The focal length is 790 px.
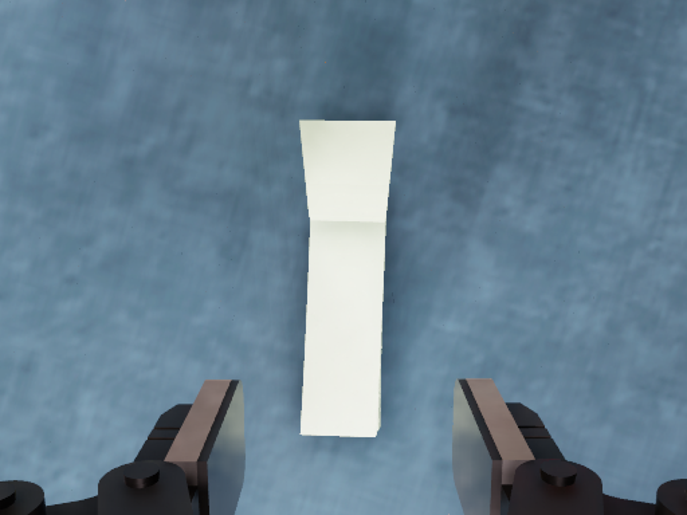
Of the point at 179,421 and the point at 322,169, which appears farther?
the point at 322,169

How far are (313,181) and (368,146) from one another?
20 mm

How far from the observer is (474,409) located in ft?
0.45

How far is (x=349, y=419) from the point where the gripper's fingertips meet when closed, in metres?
0.05

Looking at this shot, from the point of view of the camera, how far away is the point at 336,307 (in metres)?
0.20

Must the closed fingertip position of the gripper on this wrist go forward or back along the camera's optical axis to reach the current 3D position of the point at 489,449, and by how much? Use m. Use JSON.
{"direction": "back", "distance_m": 0.030}

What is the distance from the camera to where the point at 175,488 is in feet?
0.36

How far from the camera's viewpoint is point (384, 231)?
0.20 meters

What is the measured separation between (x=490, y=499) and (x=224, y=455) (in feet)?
0.15

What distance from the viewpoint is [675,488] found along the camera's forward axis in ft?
0.36

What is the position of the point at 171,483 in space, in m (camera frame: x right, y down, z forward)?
(-0.024, 0.032, 0.111)

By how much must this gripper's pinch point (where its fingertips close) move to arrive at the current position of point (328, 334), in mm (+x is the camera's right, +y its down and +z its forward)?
(-5, -15, 51)

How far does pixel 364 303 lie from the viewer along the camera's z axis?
0.20 metres

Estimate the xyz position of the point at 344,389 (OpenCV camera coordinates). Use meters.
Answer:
(0.000, 0.034, 0.205)

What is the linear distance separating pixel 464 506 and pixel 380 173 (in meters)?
0.07

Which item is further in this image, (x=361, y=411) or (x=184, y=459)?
(x=361, y=411)

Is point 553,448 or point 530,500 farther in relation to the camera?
point 553,448

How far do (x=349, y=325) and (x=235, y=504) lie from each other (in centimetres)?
6.8

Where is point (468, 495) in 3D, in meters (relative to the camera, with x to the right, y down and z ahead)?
(0.022, 0.042, 0.141)

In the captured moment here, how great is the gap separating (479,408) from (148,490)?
0.193ft

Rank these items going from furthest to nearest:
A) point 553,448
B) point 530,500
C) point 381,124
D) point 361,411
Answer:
point 361,411 > point 381,124 > point 553,448 > point 530,500

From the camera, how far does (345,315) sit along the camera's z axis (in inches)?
8.06

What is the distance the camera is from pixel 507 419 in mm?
134

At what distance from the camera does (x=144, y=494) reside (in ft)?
0.36

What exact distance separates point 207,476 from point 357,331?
0.09m

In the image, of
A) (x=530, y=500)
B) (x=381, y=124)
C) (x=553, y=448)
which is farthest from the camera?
(x=381, y=124)

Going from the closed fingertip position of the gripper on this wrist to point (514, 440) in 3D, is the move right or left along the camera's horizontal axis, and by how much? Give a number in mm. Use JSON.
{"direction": "right", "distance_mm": 26}
